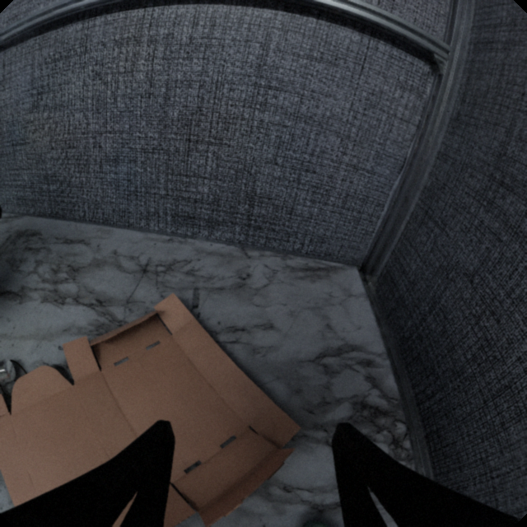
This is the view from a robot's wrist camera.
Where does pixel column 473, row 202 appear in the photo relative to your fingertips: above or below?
Pixel column 473, row 202 appears above the fingertips in the photo.
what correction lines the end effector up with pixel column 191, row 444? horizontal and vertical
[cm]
6.4 centimeters to the left and 13.3 centimeters down, roughly.
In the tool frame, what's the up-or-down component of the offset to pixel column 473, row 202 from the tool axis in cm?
It's 10.6 centimeters up.
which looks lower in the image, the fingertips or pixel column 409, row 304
In the image, the fingertips appear lower than pixel column 409, row 304.
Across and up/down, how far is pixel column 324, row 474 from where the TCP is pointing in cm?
It needs 6.7 centimeters to the right and 16.9 centimeters down.
